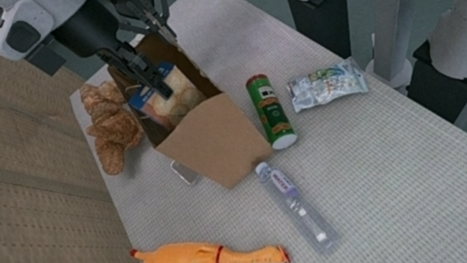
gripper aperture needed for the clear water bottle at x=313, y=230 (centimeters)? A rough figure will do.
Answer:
5 cm
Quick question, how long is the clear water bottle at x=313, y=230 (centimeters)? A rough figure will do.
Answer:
21 cm
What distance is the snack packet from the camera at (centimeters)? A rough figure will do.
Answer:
66 cm
